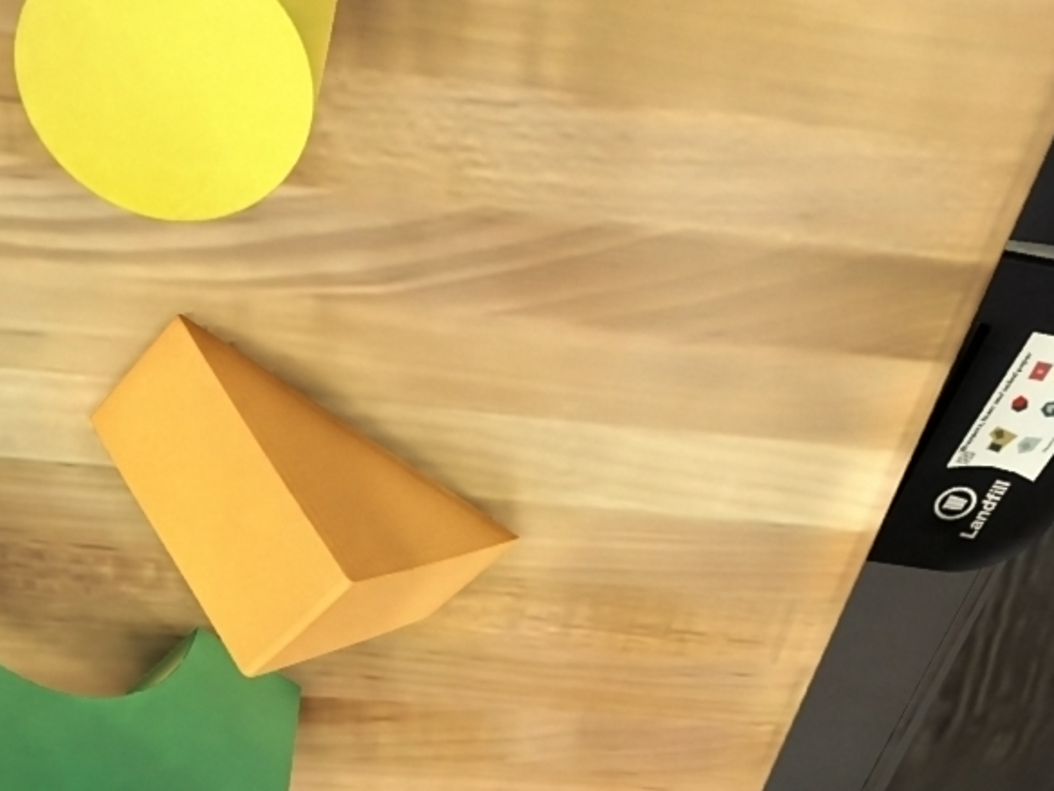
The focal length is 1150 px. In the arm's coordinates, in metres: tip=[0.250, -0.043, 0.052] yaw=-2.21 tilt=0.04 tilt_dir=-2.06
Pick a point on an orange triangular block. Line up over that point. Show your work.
Orange triangular block: pixel (282, 481)
Where the gripper would land: (460, 176)
Error right in the image ~ -0.039 m
Error up in the image ~ -0.053 m
Image right, in the arm's axes = (cos(yaw), sin(yaw)) = (cos(-2.21), sin(-2.21)) = (-0.597, -0.803)
Image up, in the arm's axes = (-sin(yaw), cos(yaw)) = (0.803, -0.597)
Move = error right * image right + error up * image up = -0.039 * (-0.597, -0.803) + (-0.053) * (0.803, -0.597) = (-0.019, 0.063) m
Goal = tip + move = (0.250, -0.043) + (-0.019, 0.063) = (0.231, 0.020) m
Distance to move = sqrt((-0.019)**2 + 0.063**2) = 0.066 m
Lined up already (within 0.02 m)? 0.066 >= 0.02, so no
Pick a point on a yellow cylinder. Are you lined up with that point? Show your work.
Yellow cylinder: pixel (127, 64)
Where the gripper would land: (460, 176)
Error right in the image ~ -0.043 m
Error up in the image ~ 0.050 m
Image right, in the arm's axes = (cos(yaw), sin(yaw)) = (cos(-2.21), sin(-2.21)) = (-0.597, -0.803)
Image up, in the arm's axes = (-sin(yaw), cos(yaw)) = (0.803, -0.597)
Move = error right * image right + error up * image up = -0.043 * (-0.597, -0.803) + 0.050 * (0.803, -0.597) = (0.066, 0.005) m
Goal = tip + move = (0.250, -0.043) + (0.066, 0.005) = (0.316, -0.038) m
Distance to move = sqrt(0.066**2 + 0.005**2) = 0.066 m
Lined up (within 0.02 m)? 0.066 >= 0.02, so no
